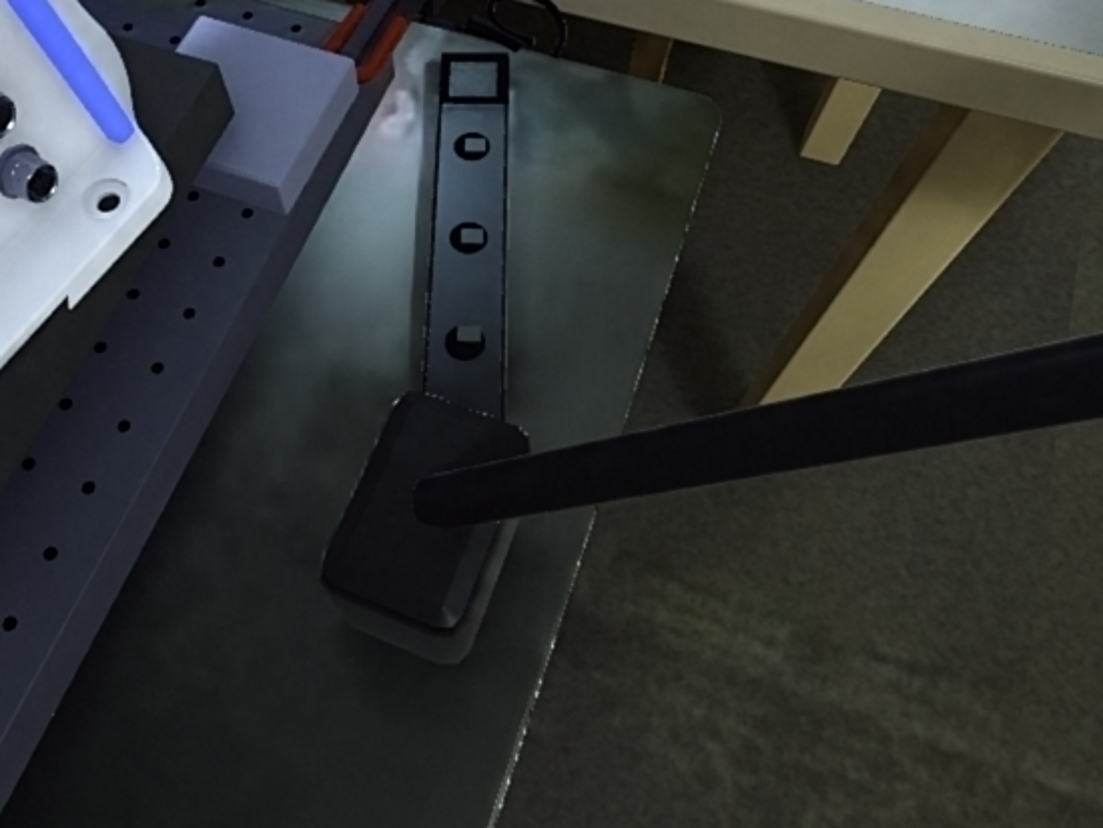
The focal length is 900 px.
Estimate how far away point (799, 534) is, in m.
1.06
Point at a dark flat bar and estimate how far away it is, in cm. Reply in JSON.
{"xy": [468, 307], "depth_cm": 35.3}
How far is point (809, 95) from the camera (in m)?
1.35
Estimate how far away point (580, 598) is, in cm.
103.5
